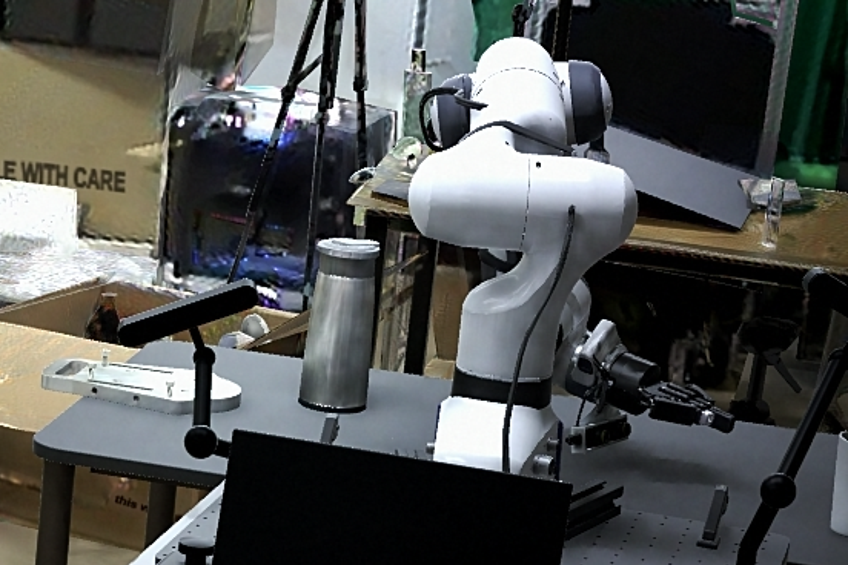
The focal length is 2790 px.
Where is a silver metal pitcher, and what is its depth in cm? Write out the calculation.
Pixel: (324, 363)
Endpoints: (307, 331), (371, 337)
Apparent span = √((371 − 307)² + (337 − 331)²) = 64 px
Actual span ≈ 9.0 cm
Depth = focal length × actual span ÷ apparent span = 2790 × 9.0 ÷ 64 = 392.3 cm
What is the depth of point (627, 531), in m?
3.297
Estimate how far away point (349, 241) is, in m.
3.943
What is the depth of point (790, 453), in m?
3.093
